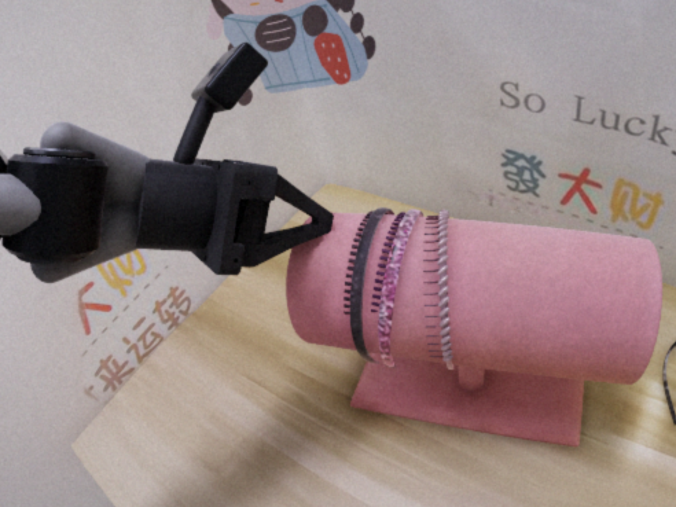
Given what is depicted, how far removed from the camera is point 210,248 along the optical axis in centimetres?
26.6

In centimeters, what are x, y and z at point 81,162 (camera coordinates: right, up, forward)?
(-12.6, 4.7, 19.3)

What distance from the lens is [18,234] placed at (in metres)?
0.182

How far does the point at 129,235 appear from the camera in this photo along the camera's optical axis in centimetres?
24.5

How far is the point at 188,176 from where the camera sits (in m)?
0.258

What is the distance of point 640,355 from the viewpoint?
0.795 ft

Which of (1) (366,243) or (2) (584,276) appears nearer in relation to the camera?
(2) (584,276)

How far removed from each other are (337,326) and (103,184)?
19.4cm

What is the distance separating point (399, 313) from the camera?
305 mm

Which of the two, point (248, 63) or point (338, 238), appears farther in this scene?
point (338, 238)

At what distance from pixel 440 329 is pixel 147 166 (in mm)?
216

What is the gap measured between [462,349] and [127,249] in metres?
0.231

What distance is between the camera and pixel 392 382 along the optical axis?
45.3 centimetres

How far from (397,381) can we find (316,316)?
167mm

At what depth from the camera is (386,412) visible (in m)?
0.435

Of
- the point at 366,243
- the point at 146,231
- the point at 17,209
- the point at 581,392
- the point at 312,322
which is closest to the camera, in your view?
the point at 17,209

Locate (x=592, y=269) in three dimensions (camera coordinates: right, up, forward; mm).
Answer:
(167, -7, 259)
